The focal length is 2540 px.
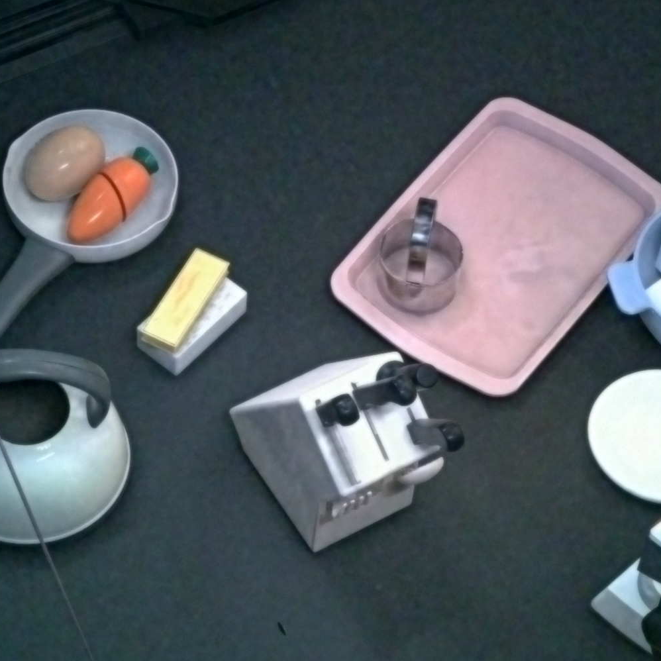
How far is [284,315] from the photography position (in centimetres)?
167.9

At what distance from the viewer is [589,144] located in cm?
176.0

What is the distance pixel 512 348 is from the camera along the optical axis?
5.488ft

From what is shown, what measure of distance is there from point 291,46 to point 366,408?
0.409m

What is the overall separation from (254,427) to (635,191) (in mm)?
346

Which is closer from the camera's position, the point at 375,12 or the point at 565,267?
the point at 565,267

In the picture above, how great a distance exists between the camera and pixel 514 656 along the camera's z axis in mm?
1549

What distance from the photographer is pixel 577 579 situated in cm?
158.2

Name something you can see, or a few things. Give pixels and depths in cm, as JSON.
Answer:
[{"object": "brown egg", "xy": [53, 161], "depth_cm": 168.7}, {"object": "metal ring", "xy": [399, 237], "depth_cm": 169.6}, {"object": "toy knife", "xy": [436, 429], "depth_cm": 145.9}]

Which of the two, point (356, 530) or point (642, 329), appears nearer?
point (356, 530)

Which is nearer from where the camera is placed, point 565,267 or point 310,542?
point 310,542

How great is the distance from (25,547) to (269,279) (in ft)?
0.852

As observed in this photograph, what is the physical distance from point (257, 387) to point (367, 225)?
6.00 inches

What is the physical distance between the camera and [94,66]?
1788mm

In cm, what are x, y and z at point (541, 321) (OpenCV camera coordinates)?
(14.0, -0.6, 168.6)

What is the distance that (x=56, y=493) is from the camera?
1.536m

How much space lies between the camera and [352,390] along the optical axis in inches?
58.76

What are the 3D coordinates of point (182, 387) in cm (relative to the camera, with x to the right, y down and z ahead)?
(-9.6, 3.7, 164.3)
